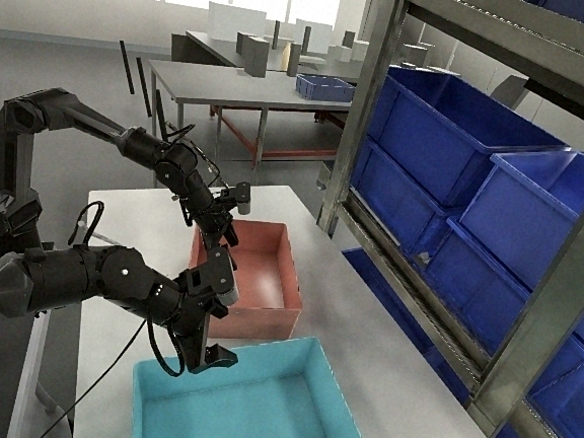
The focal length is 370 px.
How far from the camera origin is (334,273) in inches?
40.25

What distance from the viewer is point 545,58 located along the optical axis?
0.578 metres

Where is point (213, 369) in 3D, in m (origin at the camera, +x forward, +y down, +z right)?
(0.642, 0.264, -0.138)

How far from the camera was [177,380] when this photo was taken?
0.628 meters

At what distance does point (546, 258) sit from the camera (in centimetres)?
68.7

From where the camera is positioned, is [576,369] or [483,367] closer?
[576,369]

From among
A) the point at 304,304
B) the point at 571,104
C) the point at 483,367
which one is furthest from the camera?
the point at 304,304

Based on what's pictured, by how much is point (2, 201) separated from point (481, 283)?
1.018m

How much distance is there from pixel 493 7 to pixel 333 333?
72.4 cm

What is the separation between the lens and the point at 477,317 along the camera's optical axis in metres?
0.825

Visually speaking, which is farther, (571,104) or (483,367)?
(483,367)

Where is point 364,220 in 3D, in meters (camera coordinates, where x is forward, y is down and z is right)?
(1.054, 0.004, 0.208)

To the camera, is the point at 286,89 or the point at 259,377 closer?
the point at 259,377

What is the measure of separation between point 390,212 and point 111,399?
782mm

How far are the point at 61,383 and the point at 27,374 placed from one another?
34.07 inches

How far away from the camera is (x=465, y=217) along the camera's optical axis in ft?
2.722

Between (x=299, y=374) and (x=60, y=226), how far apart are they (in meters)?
1.919

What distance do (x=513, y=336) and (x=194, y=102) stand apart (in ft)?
4.895

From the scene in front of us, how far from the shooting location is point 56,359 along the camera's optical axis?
4.643 feet

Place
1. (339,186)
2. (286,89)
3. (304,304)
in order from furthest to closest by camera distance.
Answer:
(286,89) → (339,186) → (304,304)

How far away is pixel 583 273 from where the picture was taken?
0.563 m

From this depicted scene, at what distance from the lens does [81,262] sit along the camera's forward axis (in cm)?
36.6

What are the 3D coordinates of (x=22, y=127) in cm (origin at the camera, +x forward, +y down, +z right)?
(62.1, -15.6, -45.7)
